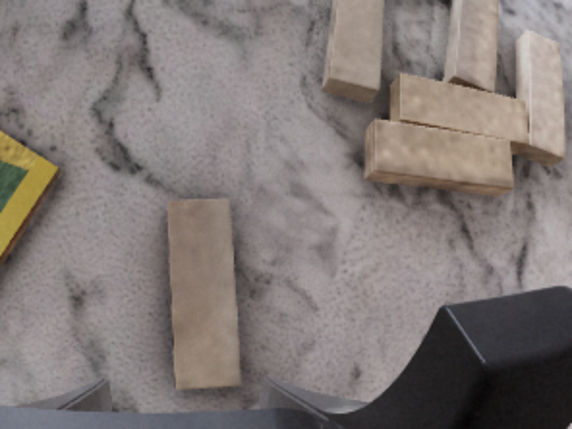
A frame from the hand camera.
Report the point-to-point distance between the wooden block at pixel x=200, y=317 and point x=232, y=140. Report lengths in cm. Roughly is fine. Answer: Estimated: 8 cm.
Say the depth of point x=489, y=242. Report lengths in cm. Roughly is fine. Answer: Somewhere near 24 cm.
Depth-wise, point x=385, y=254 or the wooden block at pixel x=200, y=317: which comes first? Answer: It's the wooden block at pixel x=200, y=317.
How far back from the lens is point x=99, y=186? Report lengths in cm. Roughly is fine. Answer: About 21 cm from the camera.
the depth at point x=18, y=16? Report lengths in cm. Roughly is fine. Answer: 22 cm from the camera.
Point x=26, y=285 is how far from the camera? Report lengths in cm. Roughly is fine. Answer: Maybe 20 cm.
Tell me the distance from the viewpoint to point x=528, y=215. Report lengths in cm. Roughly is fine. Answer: The depth is 25 cm.
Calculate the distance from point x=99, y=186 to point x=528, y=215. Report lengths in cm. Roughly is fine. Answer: About 21 cm, straight-line.
